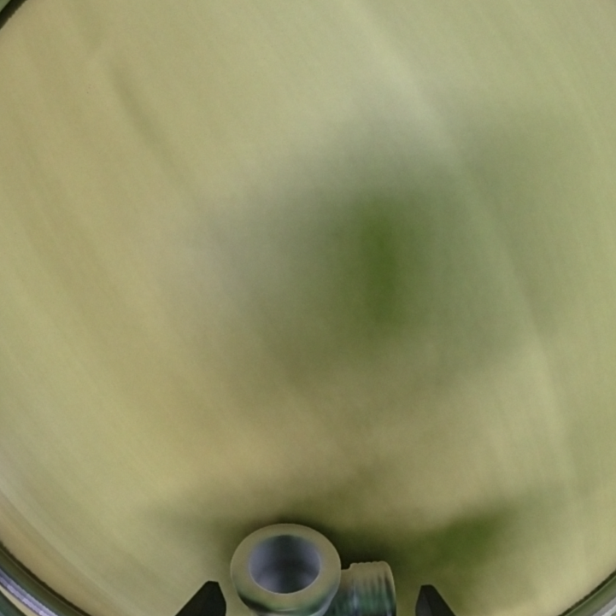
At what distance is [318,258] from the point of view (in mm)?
69

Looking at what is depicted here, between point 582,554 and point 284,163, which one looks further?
point 582,554

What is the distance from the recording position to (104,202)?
0.070m

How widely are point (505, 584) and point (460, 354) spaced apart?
0.091m

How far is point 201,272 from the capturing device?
72 mm

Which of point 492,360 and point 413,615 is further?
point 413,615

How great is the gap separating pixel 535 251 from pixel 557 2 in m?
0.056

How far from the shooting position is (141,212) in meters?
0.070

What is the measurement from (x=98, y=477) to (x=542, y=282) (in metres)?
0.121

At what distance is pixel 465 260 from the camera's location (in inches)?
2.64

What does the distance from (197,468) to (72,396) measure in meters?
0.037

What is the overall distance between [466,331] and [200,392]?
5.7 centimetres

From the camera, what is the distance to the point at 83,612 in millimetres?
121

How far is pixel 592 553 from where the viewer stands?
0.282 feet

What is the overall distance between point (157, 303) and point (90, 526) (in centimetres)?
8.5

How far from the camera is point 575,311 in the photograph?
6.7 cm

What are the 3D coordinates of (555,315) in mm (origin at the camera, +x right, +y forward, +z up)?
(51, 68, 0)

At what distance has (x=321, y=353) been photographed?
7.4 cm

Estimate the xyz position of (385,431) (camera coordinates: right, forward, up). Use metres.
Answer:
(0.017, 0.078, -0.026)

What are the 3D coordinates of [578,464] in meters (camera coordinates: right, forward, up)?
(0.071, 0.077, -0.040)
